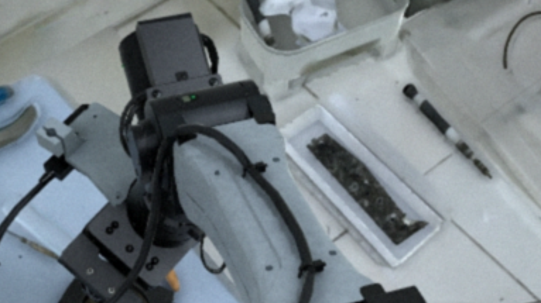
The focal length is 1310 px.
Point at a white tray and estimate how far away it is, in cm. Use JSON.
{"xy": [397, 192], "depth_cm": 154.7}
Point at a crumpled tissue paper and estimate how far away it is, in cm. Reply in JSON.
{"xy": [322, 21], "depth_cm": 157.0}
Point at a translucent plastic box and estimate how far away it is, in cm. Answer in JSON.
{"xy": [468, 73], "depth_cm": 165.4}
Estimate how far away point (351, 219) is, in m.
1.519
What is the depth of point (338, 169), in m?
1.550
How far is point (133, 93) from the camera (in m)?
0.876
